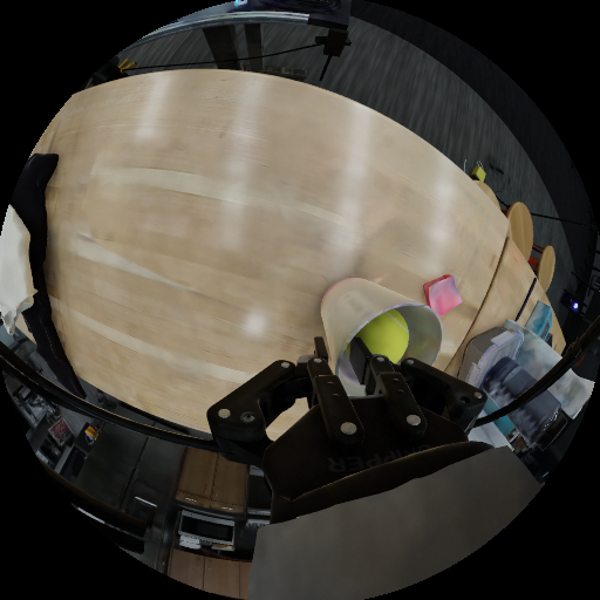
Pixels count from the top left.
Operator: What's the distance from my viewpoint to the pink sticky notes near <445, 294>? Measure in metres. Format: JSON
Robot: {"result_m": 0.269}
Operator: Is the separation between the spot at pixel <176, 151> and the camera under 0.1 metres? Format: JSON
Robot: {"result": false}
Operator: Tell me the distance between the spot at pixel <109, 170> and the pink sticky notes near <445, 294>. Measure in metres. Format: JSON
Robot: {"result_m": 0.517}
Operator: Guess how far the spot at pixel <117, 288> is from the lens. Measure in metres. Format: JSON
Robot: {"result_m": 0.223}
Operator: Need depth of the spot at pixel <304, 472> from the camera. Measure in metres. Format: JSON
Robot: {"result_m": 0.049}
Operator: Which lies at the greater depth: the spot at pixel <223, 189> or the spot at pixel <505, 288>? Format: JSON
Robot: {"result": "spot at pixel <505, 288>"}
